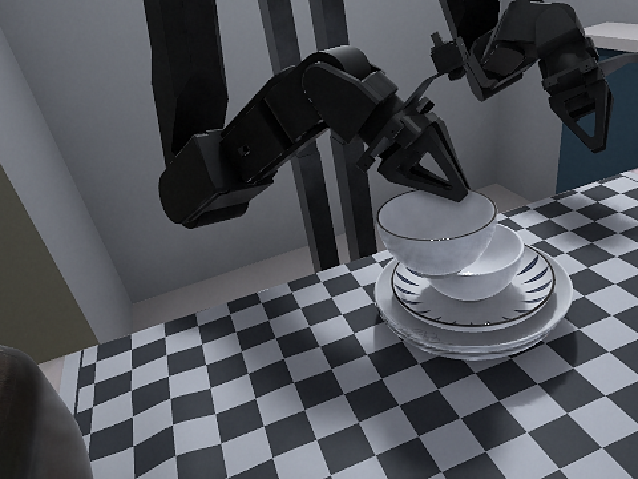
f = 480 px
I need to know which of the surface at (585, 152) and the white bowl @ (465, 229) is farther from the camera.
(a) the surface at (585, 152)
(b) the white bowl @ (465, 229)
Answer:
a
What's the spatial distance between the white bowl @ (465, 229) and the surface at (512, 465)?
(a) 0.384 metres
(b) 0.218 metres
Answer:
b
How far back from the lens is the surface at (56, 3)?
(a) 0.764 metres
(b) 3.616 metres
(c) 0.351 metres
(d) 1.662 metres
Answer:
d
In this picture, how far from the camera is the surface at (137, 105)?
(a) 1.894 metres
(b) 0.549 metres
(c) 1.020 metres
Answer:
a
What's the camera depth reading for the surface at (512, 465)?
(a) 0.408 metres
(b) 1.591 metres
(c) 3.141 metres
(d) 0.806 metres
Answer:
a
